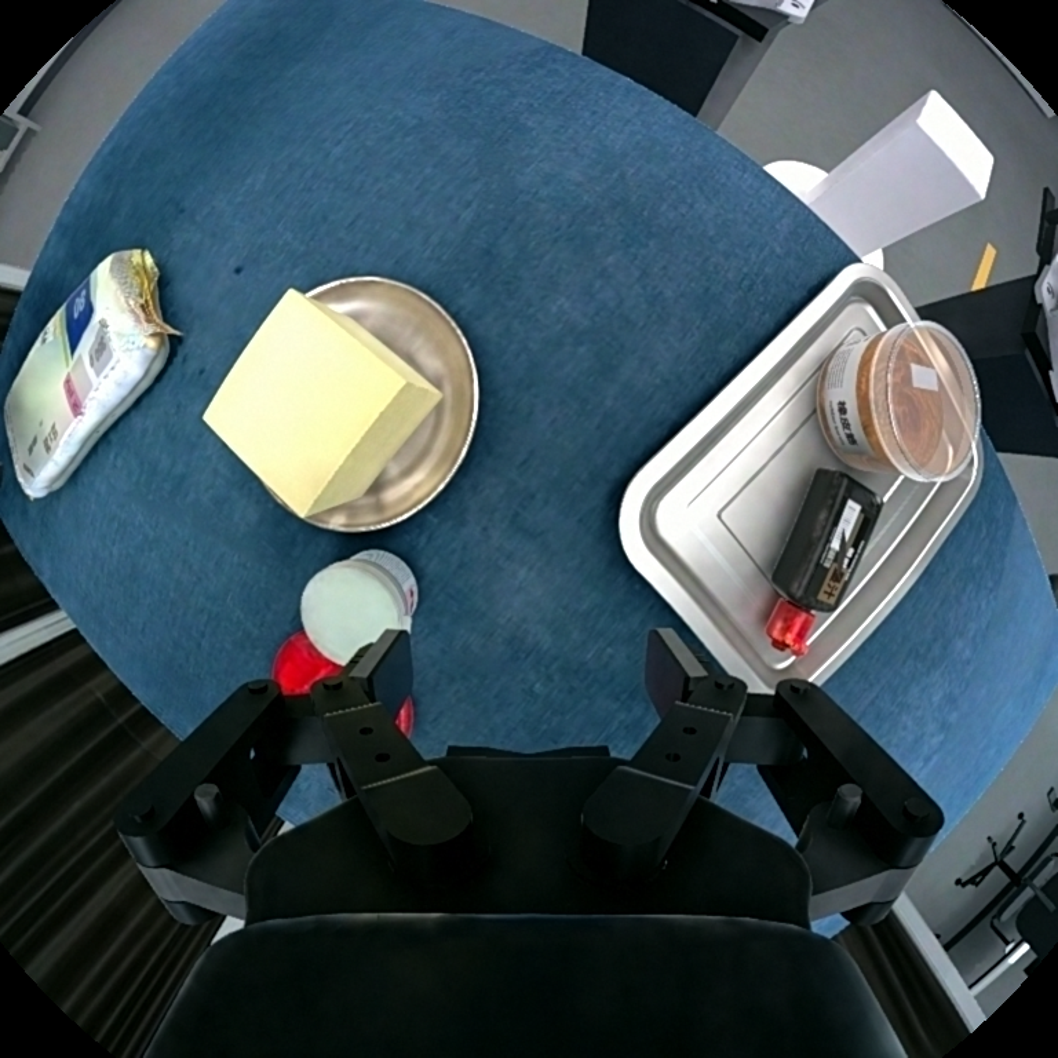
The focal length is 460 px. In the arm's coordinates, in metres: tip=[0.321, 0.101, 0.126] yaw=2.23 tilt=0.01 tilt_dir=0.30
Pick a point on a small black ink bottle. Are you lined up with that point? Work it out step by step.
Small black ink bottle: at (809, 565)
Spot straight below the gripper: (530, 571)
Error right in the image ≈ 0.148 m
Error up in the image ≈ 0.011 m
Image right, in the arm's axes = (cos(yaw), sin(yaw)) = (cos(2.23), sin(2.23)) = (-0.612, 0.790)
Image up, in the arm's axes = (-sin(yaw), cos(yaw)) = (-0.790, -0.612)
Move = error right × image right + error up × image up = 0.148 × (-0.612, 0.790) + 0.011 × (-0.790, -0.612) = (-0.099, 0.110) m
Target = tip + move = (0.321, 0.101) + (-0.099, 0.110) = (0.222, 0.211) m
Length of the move = √((-0.099)² + 0.110²) = 0.148 m
Lined up (within 0.02 m)? 0.148 ≥ 0.02, so no
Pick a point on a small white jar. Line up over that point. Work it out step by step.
Small white jar: at (393, 564)
Spot straight below the gripper: (530, 571)
Error right in the image ≈ -0.071 m
Error up in the image ≈ 0.007 m
Image right, in the arm's axes = (cos(yaw), sin(yaw)) = (cos(2.23), sin(2.23)) = (-0.612, 0.790)
Image up, in the arm's axes = (-sin(yaw), cos(yaw)) = (-0.790, -0.612)
Move = error right × image right + error up × image up = -0.071 × (-0.612, 0.790) + 0.007 × (-0.790, -0.612) = (0.038, -0.060) m
Target = tip + move = (0.321, 0.101) + (0.038, -0.060) = (0.359, 0.041) m
Length of the move = √(0.038² + (-0.060)²) = 0.071 m
Already lined up (within 0.02 m)? 0.071 ≥ 0.02, so no
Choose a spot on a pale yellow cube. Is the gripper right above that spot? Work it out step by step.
Pale yellow cube: at (314, 408)
Spot straight below the gripper: (530, 571)
Error right in the image ≈ -0.085 m
Error up in the image ≈ 0.085 m
Image right, in the arm's axes = (cos(yaw), sin(yaw)) = (cos(2.23), sin(2.23)) = (-0.612, 0.790)
Image up, in the arm's axes = (-sin(yaw), cos(yaw)) = (-0.790, -0.612)
Move = error right × image right + error up × image up = -0.085 × (-0.612, 0.790) + 0.085 × (-0.790, -0.612) = (-0.015, -0.119) m
Target = tip + move = (0.321, 0.101) + (-0.015, -0.119) = (0.306, -0.018) m
Length of the move = √((-0.015)² + (-0.119)²) = 0.120 m
Lined up (within 0.02 m)? 0.120 ≥ 0.02, so no
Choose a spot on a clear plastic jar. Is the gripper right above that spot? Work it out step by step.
Clear plastic jar: at (850, 358)
Spot straight below the gripper: (530, 571)
Error right in the image ≈ 0.172 m
Error up in the image ≈ 0.122 m
Image right, in the arm's axes = (cos(yaw), sin(yaw)) = (cos(2.23), sin(2.23)) = (-0.612, 0.790)
Image up, in the arm's axes = (-sin(yaw), cos(yaw)) = (-0.790, -0.612)
Move = error right × image right + error up × image up = 0.172 × (-0.612, 0.790) + 0.122 × (-0.790, -0.612) = (-0.202, 0.061) m
Target = tip + move = (0.321, 0.101) + (-0.202, 0.061) = (0.119, 0.162) m
Length of the move = √((-0.202)² + 0.061²) = 0.211 m
Lined up (within 0.02 m)? 0.211 ≥ 0.02, so no
